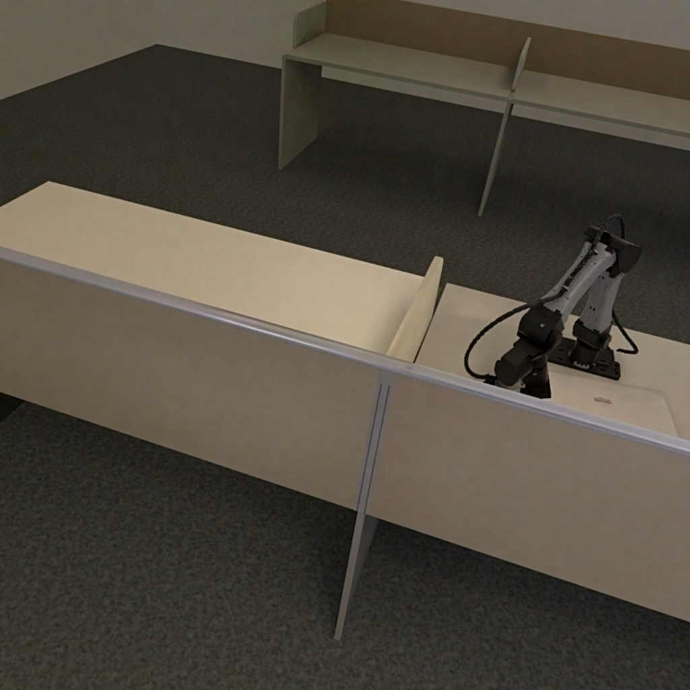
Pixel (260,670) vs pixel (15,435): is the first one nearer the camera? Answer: Yes
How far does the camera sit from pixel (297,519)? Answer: It's roughly 2.04 m from the lens.
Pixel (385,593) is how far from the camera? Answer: Depth: 1.87 m.
